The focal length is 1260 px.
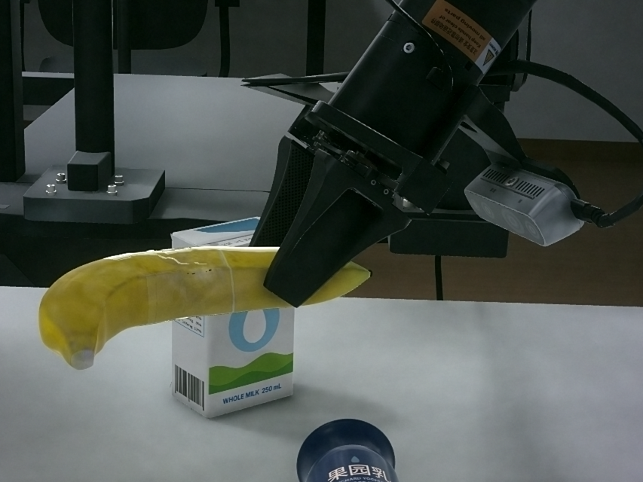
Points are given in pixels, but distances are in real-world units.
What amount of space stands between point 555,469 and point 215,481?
0.186m

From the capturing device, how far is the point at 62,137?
4.440 feet

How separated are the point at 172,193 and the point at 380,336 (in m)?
0.336

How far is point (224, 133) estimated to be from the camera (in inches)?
55.12

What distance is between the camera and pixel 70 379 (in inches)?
31.08

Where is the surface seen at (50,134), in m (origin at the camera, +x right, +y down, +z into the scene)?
(-0.294, -0.116, 1.366)

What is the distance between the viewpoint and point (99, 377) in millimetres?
793

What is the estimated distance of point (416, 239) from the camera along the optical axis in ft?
3.149

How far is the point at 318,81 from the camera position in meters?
0.663

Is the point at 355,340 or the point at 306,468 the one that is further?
the point at 355,340

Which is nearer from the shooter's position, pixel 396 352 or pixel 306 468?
pixel 306 468

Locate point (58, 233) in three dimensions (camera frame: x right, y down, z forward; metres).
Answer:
(-0.221, -0.007, 1.058)

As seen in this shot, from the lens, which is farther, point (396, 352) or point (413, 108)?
point (396, 352)

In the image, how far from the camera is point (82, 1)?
106.5 centimetres

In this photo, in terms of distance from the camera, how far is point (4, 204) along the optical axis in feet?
3.567

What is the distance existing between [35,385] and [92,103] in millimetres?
376

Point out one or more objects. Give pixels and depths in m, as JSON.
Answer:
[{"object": "yellow banana", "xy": [71, 307], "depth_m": 0.542}]

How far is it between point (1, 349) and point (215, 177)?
1.344 feet
